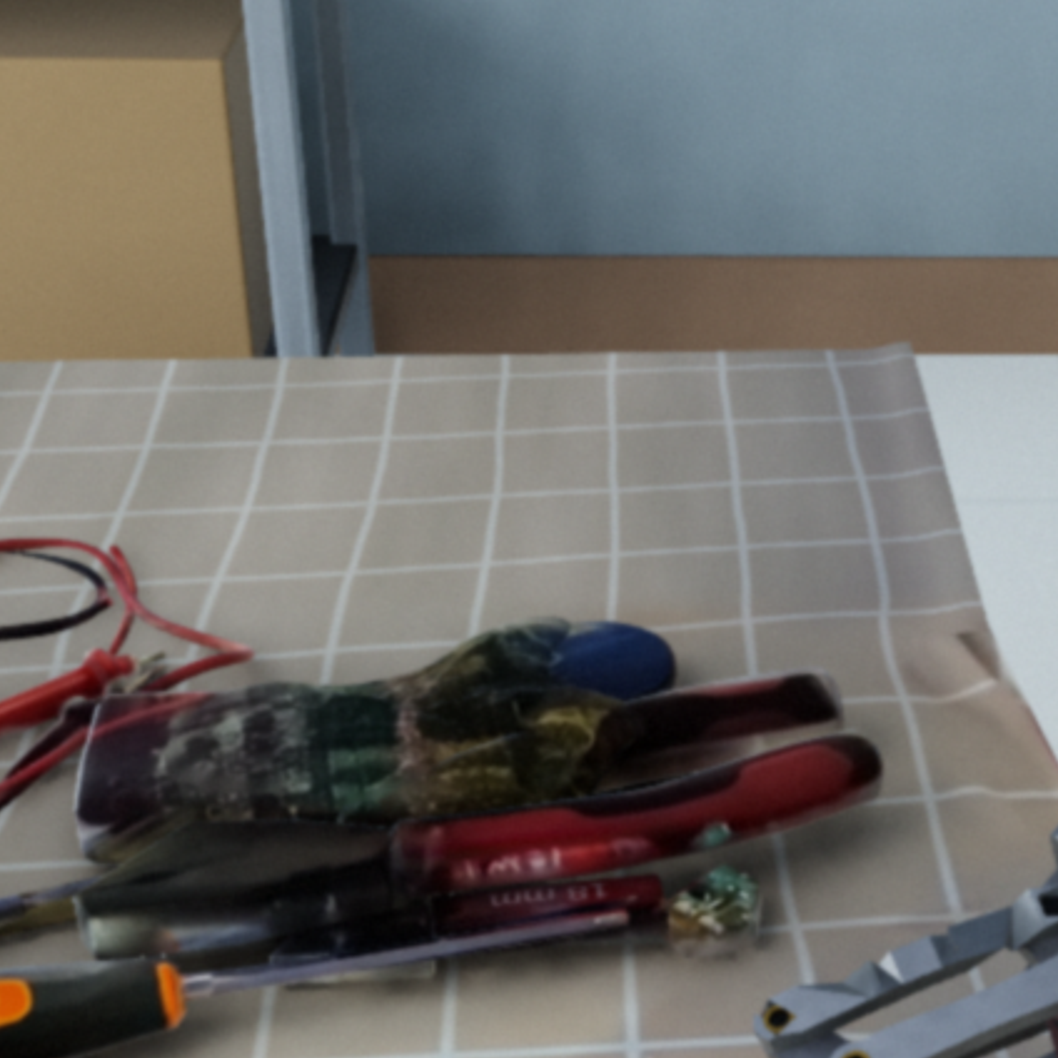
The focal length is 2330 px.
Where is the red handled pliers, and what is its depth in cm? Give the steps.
Location: (273, 882)
Edge pixels: (74, 897), (865, 734)
Apparent size = √((865 − 74)² + (897 − 734)²) = 808 px
Physical size ≈ 20.2 cm
Distance = focal length × physical size / apparent size = 2330 × 20.2 / 808 = 58.2 cm
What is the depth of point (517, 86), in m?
2.138
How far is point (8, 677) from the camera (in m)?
0.691
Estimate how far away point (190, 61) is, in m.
1.749
